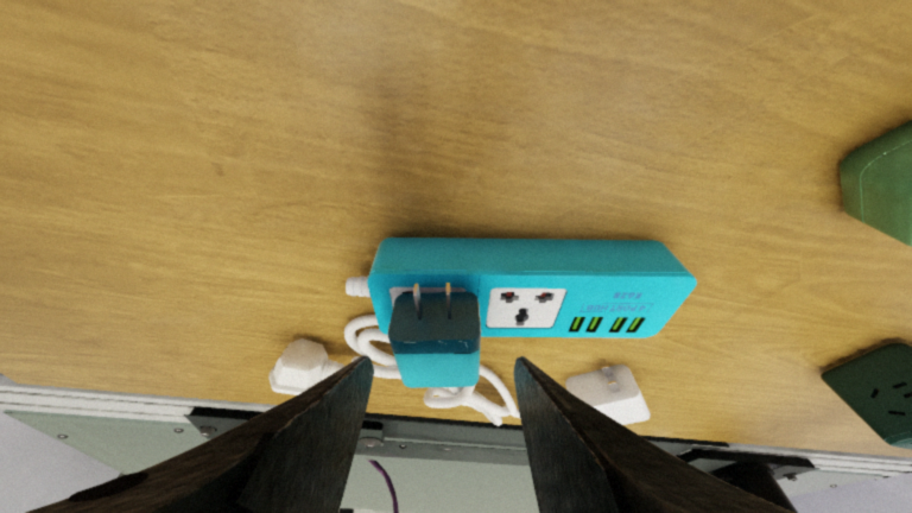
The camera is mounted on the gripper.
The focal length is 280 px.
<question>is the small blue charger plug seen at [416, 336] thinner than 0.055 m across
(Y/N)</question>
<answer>Y.</answer>
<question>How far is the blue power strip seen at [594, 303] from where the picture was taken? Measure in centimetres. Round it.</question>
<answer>14</answer>
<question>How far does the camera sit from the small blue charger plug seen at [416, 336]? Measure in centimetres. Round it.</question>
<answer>11</answer>
